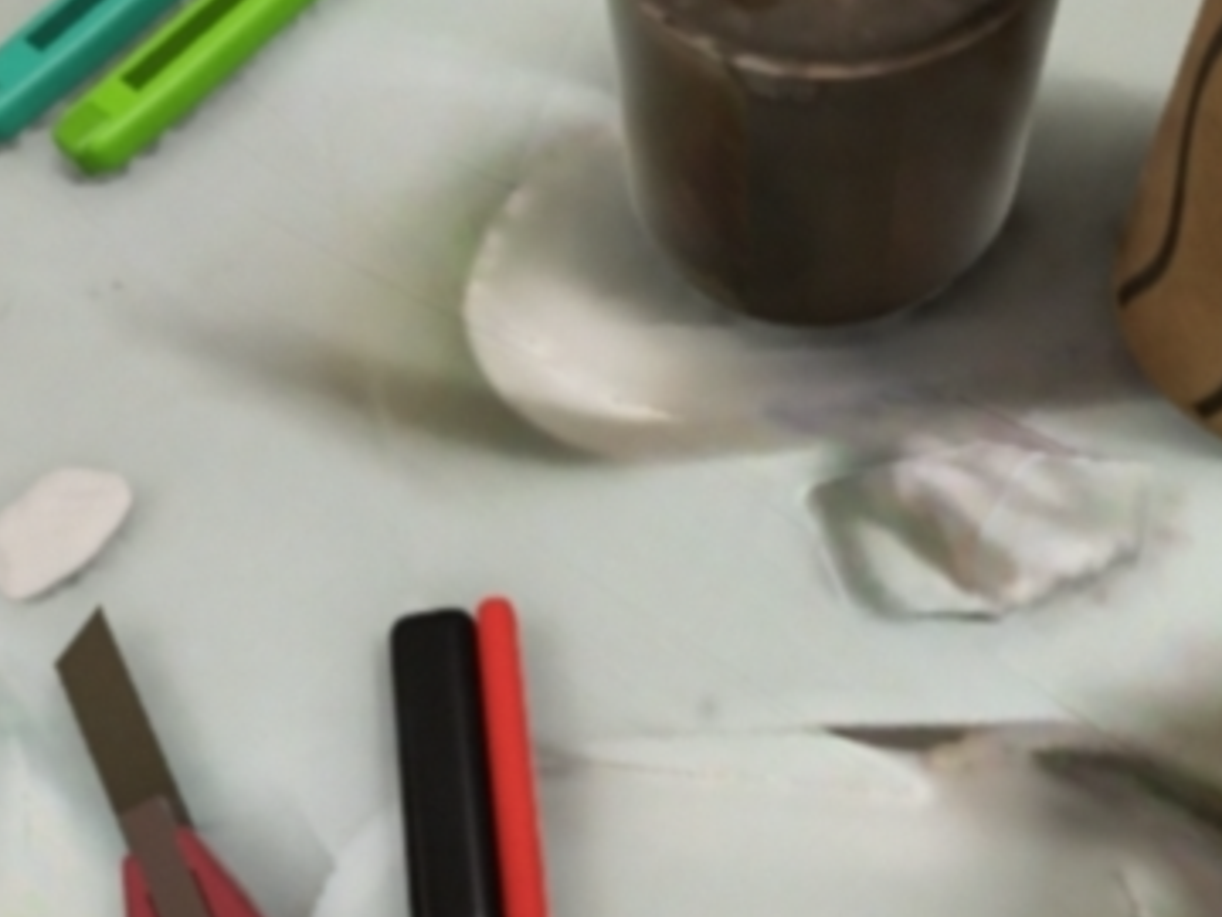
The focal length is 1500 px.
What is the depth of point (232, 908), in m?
0.212
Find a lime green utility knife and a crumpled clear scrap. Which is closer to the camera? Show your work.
Lime green utility knife: pixel (229, 42), depth ≈ 27.7 cm
Crumpled clear scrap: pixel (969, 507), depth ≈ 22.8 cm
Depths: 22.8 < 27.7
Closer to the camera: crumpled clear scrap
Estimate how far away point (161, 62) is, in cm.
27.4
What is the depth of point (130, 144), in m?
0.274
